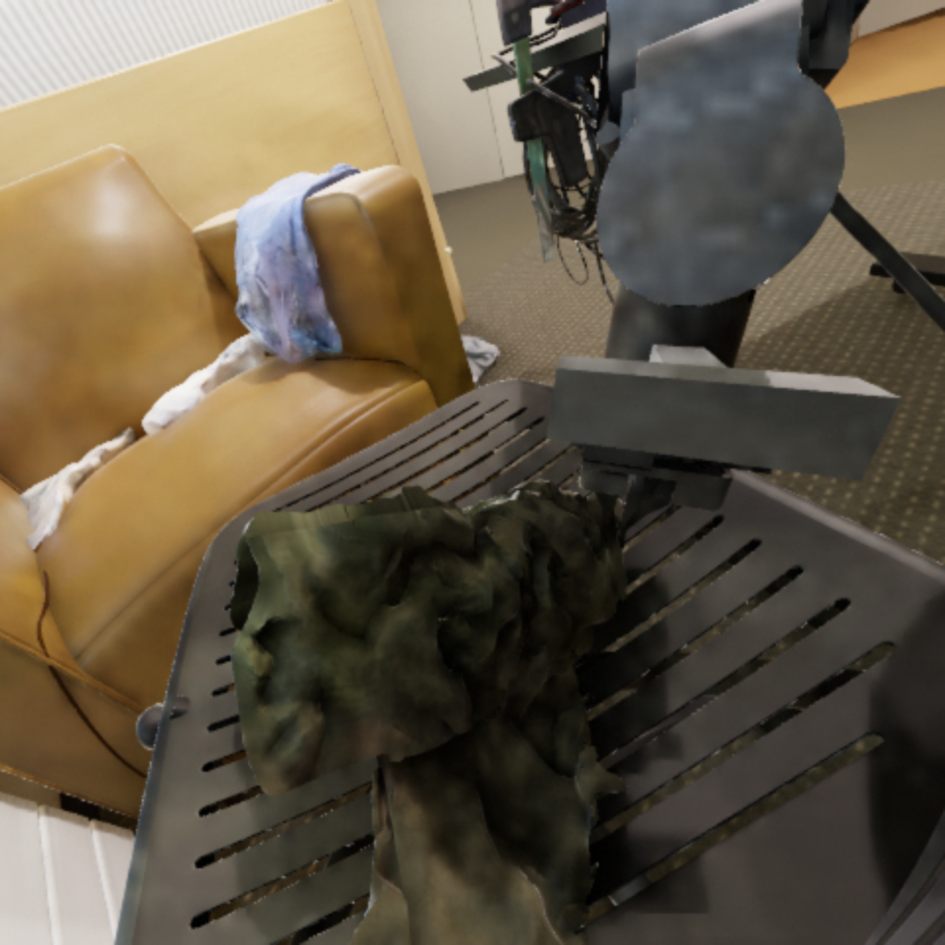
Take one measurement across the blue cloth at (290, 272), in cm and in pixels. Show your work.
True size ≈ 29.3 cm
Edge pixels: (281, 356), (301, 173)
Apparent size = √((301 − 281)² + (356 − 173)²) = 184 px
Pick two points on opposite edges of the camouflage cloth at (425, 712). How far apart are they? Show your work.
True size ≈ 18.6 cm
Edge pixels: (238, 712), (588, 712)
Apparent size = 588 − 238 = 350 px
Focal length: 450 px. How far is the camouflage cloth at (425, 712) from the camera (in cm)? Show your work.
Distance from the camera = focal length × true size / apparent size = 450 × 18.6 / 350 = 23.9 cm
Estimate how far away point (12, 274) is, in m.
0.768
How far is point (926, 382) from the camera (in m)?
0.878
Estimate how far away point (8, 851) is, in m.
0.436
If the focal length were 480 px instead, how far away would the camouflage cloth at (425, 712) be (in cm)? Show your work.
Distance from the camera = focal length × true size / apparent size = 480 × 18.6 / 350 = 25.5 cm
